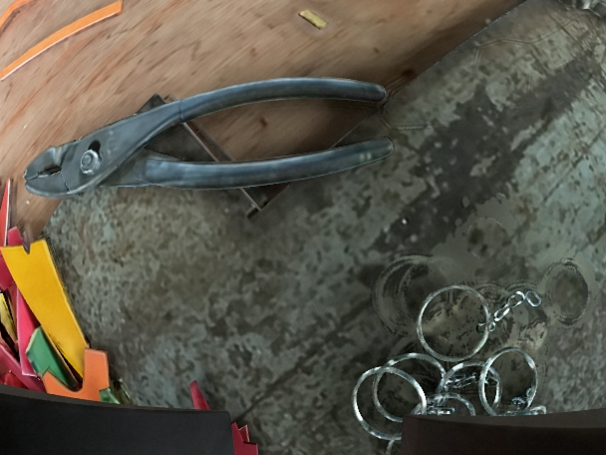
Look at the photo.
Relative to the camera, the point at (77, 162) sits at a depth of 13.2cm.
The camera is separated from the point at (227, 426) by 6.4cm.
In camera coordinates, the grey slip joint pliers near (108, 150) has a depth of 13.1cm.
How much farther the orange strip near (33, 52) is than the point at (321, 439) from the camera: 5.8cm.
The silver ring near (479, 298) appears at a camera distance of 11.2cm.
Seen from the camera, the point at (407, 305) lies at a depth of 11.9cm.
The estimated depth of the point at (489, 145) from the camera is 12.1cm.
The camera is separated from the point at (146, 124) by 12.9cm.
